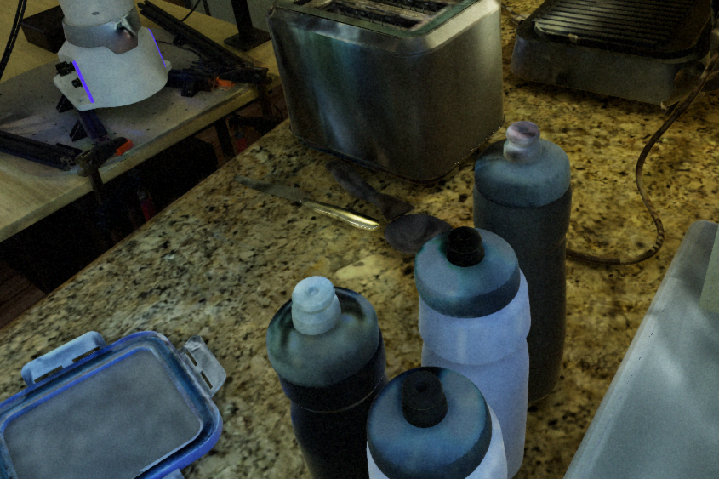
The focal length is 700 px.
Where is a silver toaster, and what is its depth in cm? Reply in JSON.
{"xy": [367, 41], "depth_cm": 76.0}
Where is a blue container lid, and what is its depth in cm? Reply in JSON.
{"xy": [73, 455], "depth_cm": 60.3}
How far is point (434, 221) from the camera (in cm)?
79.9
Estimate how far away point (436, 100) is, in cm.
77.6
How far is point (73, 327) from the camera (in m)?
0.730
